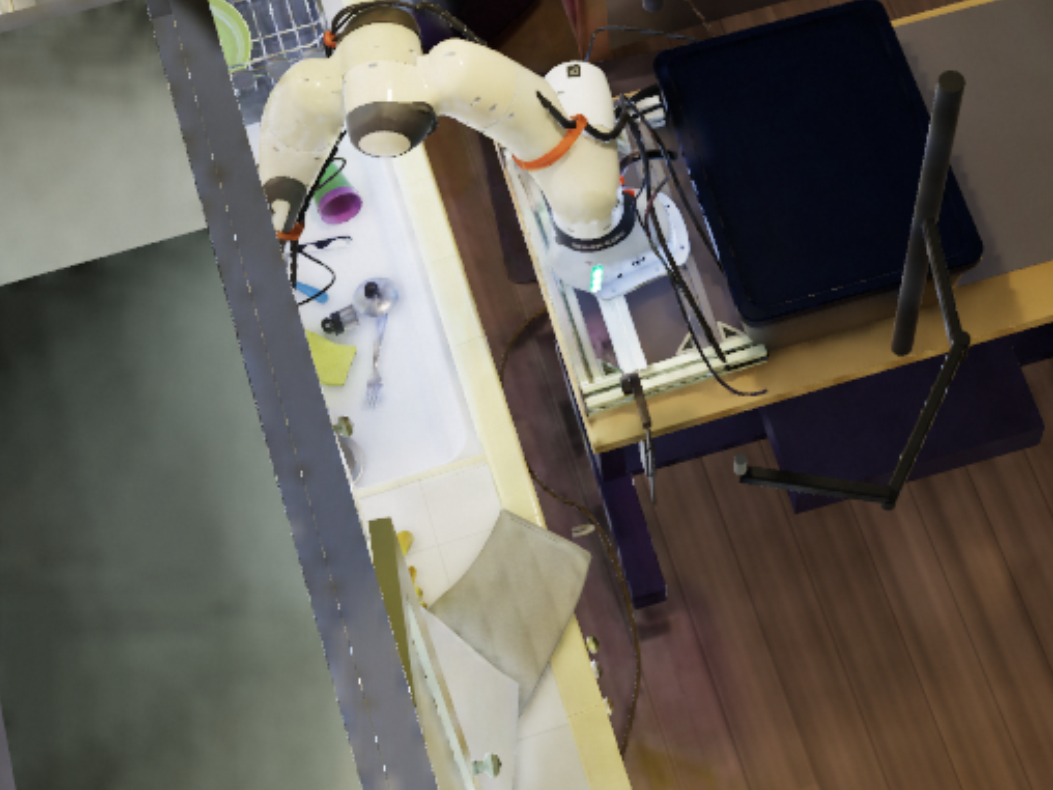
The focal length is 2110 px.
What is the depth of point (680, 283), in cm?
325.8
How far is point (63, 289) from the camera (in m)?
2.11
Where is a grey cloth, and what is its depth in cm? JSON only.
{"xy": [523, 569], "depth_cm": 316.0}
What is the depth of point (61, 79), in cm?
186.7
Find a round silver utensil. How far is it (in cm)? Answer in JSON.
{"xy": [382, 297], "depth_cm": 358.7}
